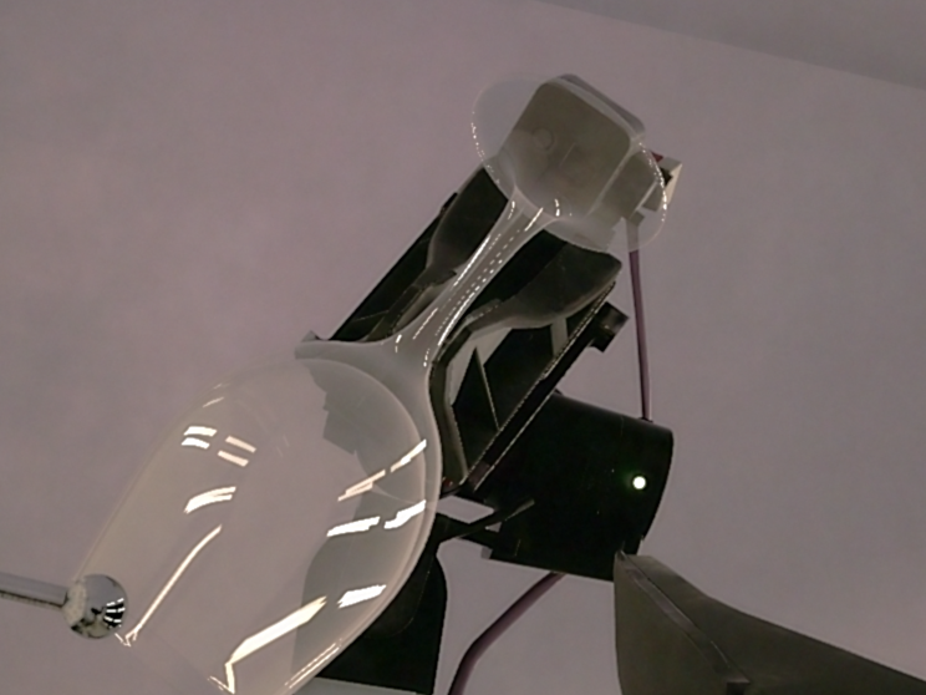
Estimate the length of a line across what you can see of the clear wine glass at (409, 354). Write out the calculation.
Physical span: about 20.8 cm
Endpoints: (148, 668), (612, 111)
Span in the image = sqrt((612 - 148)^2 + (668 - 111)^2) = 725 px
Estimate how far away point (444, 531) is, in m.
0.54
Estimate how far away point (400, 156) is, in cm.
86.2
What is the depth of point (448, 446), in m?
0.43
